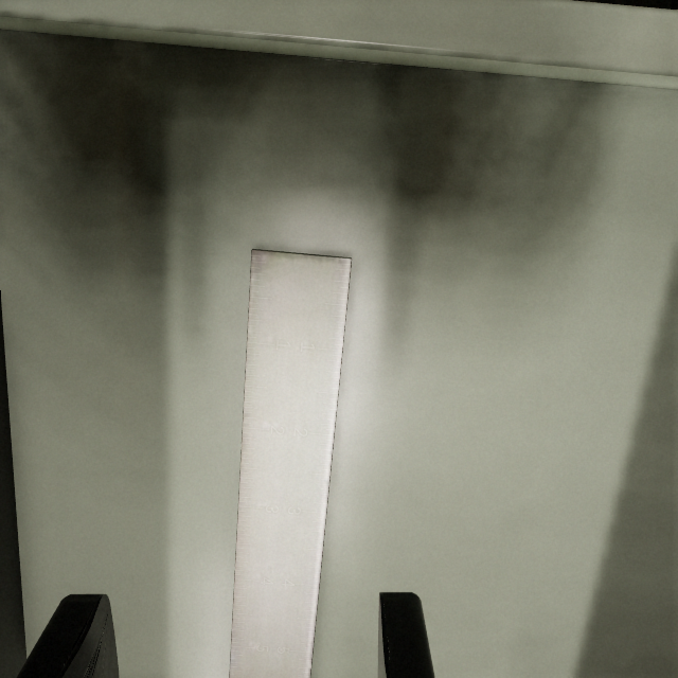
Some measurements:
Find the depth of the metal ruler near x=284, y=318. 194 mm
camera to pixel x=141, y=9 distance pls 116 mm
Estimate depth: pixel x=184, y=568. 223 mm
